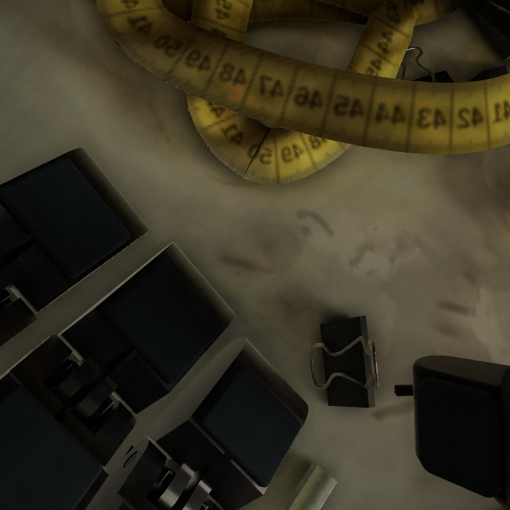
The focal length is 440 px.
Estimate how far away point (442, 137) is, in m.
0.11
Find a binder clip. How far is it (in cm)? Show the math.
Position in the image: (343, 361)
Edges: (338, 320), (348, 407)
Span in pixels = √((348 − 338)² + (407 − 320)²) = 88 px
Real span ≈ 2.6 cm
Depth = focal length × real span / span in pixels = 440 × 2.6 / 88 = 13.0 cm
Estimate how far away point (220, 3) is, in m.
0.13
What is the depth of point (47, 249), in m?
0.09
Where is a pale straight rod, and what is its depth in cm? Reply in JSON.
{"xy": [316, 485], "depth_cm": 13.0}
